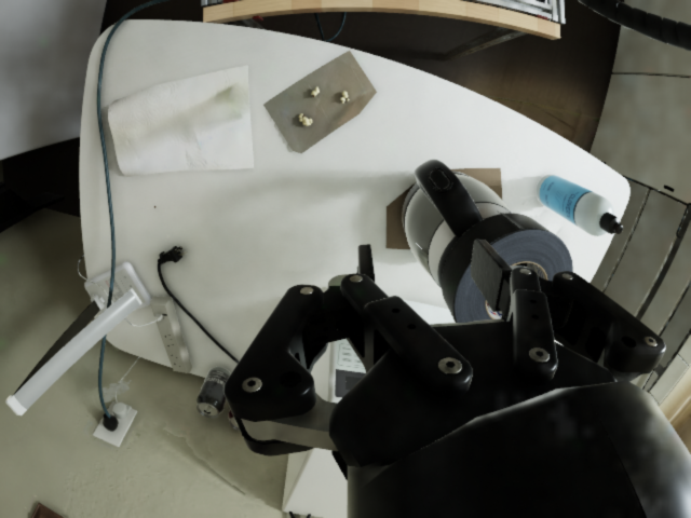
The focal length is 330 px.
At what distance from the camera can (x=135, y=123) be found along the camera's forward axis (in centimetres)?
47.3

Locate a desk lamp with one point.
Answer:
[53, 362]

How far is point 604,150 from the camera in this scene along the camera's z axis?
41.06 inches

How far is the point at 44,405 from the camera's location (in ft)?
1.659

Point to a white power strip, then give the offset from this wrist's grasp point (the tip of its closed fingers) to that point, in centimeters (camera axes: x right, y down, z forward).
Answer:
(168, 332), offset (-43.9, 16.9, 48.7)

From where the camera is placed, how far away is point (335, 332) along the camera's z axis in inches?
4.82

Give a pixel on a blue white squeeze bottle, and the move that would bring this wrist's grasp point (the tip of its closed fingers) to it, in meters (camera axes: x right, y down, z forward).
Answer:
(579, 208), offset (0.317, -0.075, 0.241)

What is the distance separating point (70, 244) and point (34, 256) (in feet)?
0.626

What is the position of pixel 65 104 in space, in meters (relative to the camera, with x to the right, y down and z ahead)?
(-1.070, -0.592, 0.837)

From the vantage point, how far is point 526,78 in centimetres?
106.6

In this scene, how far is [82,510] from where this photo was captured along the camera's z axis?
355mm

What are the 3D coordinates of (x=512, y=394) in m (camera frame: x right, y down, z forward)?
(0.042, 0.034, 0.070)

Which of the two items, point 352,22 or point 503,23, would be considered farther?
point 352,22

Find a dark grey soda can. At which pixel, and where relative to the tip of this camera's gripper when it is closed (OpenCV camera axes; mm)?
[212, 383], offset (-344, 286, 502)

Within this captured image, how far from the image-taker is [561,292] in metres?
0.112

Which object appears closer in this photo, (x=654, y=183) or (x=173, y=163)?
(x=173, y=163)

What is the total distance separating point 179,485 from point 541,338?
731 millimetres

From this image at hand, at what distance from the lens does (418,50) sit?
104.5 cm

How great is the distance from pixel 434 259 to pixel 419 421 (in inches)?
13.68

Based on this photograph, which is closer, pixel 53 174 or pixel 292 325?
pixel 292 325

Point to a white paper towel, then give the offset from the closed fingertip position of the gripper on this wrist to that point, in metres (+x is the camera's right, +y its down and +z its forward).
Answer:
[205, 112], offset (-0.276, -0.244, 0.312)

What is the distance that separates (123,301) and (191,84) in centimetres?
39.3
